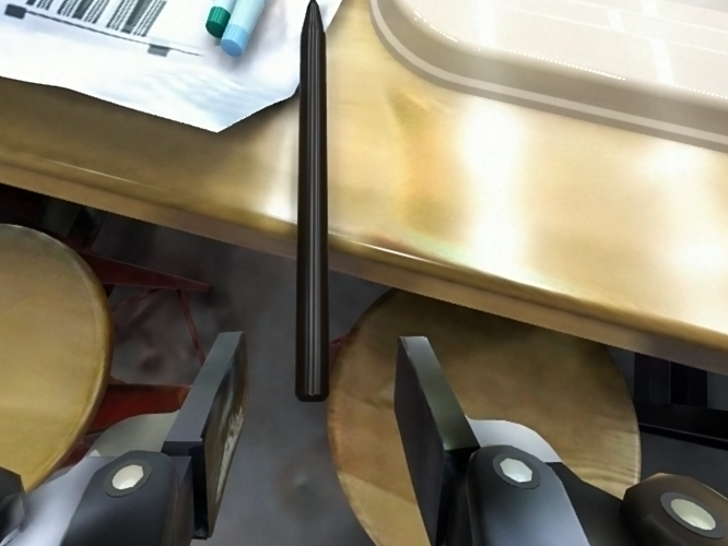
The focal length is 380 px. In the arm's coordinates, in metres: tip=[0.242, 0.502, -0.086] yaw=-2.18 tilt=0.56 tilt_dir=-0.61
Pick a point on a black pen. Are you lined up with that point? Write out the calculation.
Black pen: pixel (314, 49)
Spot straight below the gripper: (320, 367)
Gap right in the image ≈ -0.003 m
Gap up in the image ≈ 0.111 m
Image right, in the arm's axes = (cos(yaw), sin(yaw)) = (cos(-2.18), sin(-2.18)) = (-0.572, -0.820)
Image up, in the arm's axes = (-sin(yaw), cos(yaw)) = (0.820, -0.572)
Move = gap right × image right + gap up × image up = -0.003 × (-0.572, -0.820) + 0.111 × (0.820, -0.572) = (0.093, -0.061) m
Goal = tip + move = (0.242, 0.502) + (0.093, -0.061) = (0.335, 0.441) m
Distance to move = √(0.093² + (-0.061)²) = 0.111 m
Lined up (within 0.02 m)? 0.111 ≥ 0.02, so no
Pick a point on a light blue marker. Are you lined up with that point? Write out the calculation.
Light blue marker: pixel (237, 25)
Spot straight below the gripper: (320, 367)
Gap right in the image ≈ -0.031 m
Gap up in the image ≈ 0.118 m
Image right, in the arm's axes = (cos(yaw), sin(yaw)) = (cos(-2.18), sin(-2.18)) = (-0.572, -0.820)
Image up, in the arm's axes = (-sin(yaw), cos(yaw)) = (0.820, -0.572)
Move = gap right × image right + gap up × image up = -0.031 × (-0.572, -0.820) + 0.118 × (0.820, -0.572) = (0.114, -0.042) m
Goal = tip + move = (0.242, 0.502) + (0.114, -0.042) = (0.356, 0.460) m
Distance to move = √(0.114² + (-0.042)²) = 0.121 m
Lined up (within 0.02 m)? 0.121 ≥ 0.02, so no
